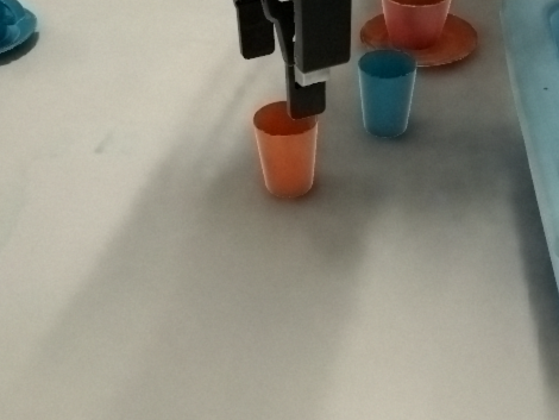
1. what is distance of the blue cup at pixel (x=393, y=99) to the camera
Report lengths in mm. Use a full sentence.
The camera sees the blue cup at pixel (x=393, y=99) at a depth of 564 mm.
2. Which of the two, the surface at (x=187, y=10) or the orange cup at pixel (x=286, y=152), is further from the camera? Use a full sentence.
Between the surface at (x=187, y=10) and the orange cup at pixel (x=286, y=152), the greater distance from the camera belongs to the surface at (x=187, y=10).
3. Can you tell how far the surface at (x=447, y=300) is from the camera (mm)? Use a full sentence.
The distance between the camera and the surface at (x=447, y=300) comes out to 464 mm.
4. camera to the surface at (x=464, y=23) distance pls
Report lengths in mm. Use a full sentence.
Seen from the camera, the surface at (x=464, y=23) lies at a depth of 699 mm.
5. I want to know how far the blue cup at pixel (x=393, y=99) is from the orange cup at pixel (x=286, y=152). Report lengths in mm. Reply in plain English.
Straight-line distance, the blue cup at pixel (x=393, y=99) to the orange cup at pixel (x=286, y=152): 98 mm.
